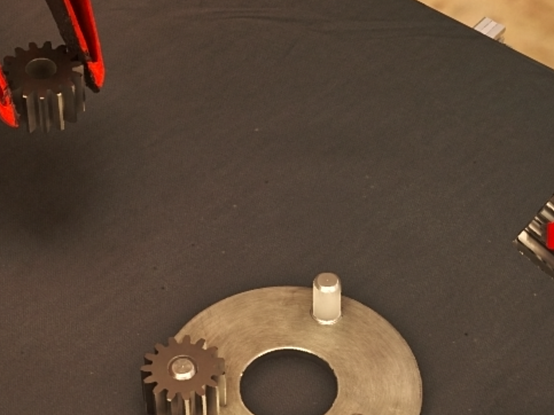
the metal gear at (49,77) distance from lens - 0.798 meters
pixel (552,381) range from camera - 0.840 meters
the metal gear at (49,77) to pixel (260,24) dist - 0.273 meters
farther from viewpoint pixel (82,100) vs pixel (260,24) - pixel (260,24)
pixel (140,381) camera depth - 0.841 meters
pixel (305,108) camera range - 0.988 meters
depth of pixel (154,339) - 0.860 meters
